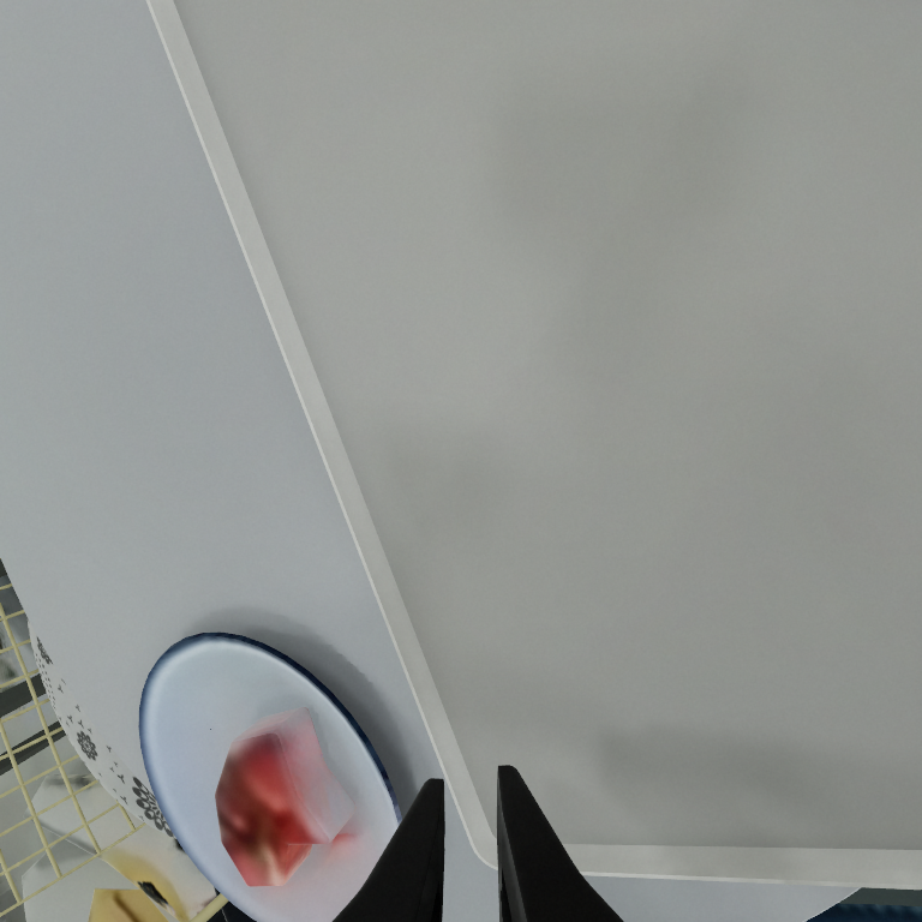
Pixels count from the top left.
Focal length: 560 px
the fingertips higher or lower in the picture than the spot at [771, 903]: higher
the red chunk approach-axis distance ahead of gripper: 0.12 metres
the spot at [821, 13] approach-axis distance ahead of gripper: 0.02 metres
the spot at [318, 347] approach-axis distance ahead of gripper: 0.06 metres
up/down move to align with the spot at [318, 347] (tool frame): 0.08 metres up
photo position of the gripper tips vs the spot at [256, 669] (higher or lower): lower
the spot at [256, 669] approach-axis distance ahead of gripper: 0.15 metres
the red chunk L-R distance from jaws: 0.09 metres left
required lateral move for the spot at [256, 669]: left
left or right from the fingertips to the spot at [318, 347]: left
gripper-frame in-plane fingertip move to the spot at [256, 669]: 0.10 metres left, then 0.07 metres down
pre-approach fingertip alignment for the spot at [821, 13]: 0.06 metres right, then 0.13 metres up
